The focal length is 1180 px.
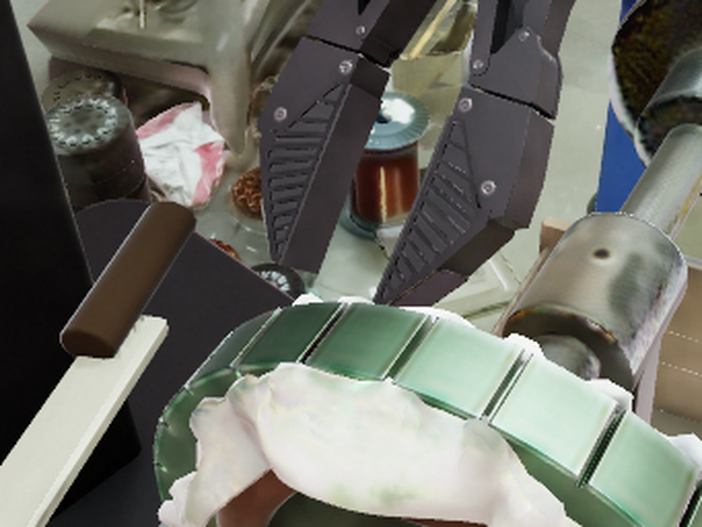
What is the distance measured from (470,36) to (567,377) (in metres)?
1.53

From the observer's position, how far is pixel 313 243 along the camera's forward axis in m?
0.41

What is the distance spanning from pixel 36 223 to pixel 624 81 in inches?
23.10

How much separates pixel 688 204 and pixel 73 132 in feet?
4.31

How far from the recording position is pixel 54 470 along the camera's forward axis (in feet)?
1.15

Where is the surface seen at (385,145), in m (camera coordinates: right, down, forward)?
(0.045, -0.153, 1.542)

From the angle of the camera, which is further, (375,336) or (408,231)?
(408,231)

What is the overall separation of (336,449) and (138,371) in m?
0.26

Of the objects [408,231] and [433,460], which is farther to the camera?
[408,231]

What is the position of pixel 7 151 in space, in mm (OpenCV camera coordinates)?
(-220, -72, 747)

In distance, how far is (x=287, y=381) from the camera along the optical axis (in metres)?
0.15

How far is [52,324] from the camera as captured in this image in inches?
33.34

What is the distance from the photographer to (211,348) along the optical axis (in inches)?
42.45

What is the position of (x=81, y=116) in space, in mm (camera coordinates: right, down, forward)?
(-344, -188, 1496)

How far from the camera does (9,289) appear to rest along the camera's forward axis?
80.2 cm

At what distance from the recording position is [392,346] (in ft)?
0.49

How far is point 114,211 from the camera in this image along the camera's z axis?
4.044 ft

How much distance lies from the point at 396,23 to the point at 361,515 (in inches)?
10.24

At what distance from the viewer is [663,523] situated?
5.46 inches

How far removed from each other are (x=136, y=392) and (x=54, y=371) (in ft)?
0.59
